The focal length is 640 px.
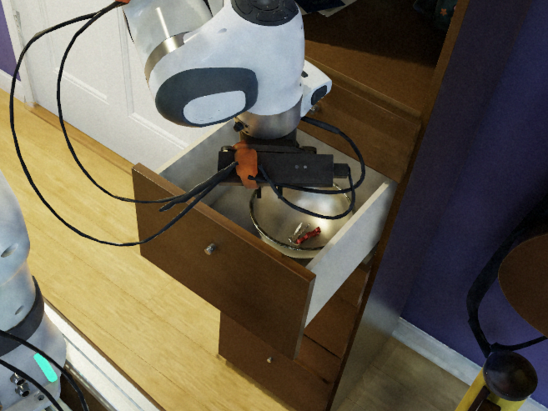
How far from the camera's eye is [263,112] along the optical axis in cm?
74.9

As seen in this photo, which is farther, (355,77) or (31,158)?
(31,158)

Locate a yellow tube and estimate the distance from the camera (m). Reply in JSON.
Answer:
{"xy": [512, 372], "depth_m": 0.772}

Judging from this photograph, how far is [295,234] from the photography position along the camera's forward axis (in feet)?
4.021

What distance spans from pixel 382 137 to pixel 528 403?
1163 mm

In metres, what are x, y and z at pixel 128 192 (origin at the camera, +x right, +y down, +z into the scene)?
(-0.523, -0.045, 2.319)

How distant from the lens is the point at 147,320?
1.965 metres

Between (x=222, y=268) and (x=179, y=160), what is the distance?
0.200 meters

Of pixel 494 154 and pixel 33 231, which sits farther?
pixel 33 231

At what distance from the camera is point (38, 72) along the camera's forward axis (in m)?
2.436

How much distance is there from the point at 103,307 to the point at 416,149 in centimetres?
128.4

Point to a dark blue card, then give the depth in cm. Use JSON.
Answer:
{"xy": [326, 2], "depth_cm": 116.7}

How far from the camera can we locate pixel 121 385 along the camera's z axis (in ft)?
2.859

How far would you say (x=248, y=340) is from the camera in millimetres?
1696

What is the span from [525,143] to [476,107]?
0.619 ft

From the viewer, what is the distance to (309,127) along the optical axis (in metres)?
1.118

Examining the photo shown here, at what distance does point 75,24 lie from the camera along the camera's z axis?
213.9cm

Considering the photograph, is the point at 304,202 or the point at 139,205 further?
the point at 304,202

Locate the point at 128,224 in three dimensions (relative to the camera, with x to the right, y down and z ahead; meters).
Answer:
(-0.500, 0.066, 2.218)

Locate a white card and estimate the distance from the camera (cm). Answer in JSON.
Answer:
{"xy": [347, 0], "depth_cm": 118.5}
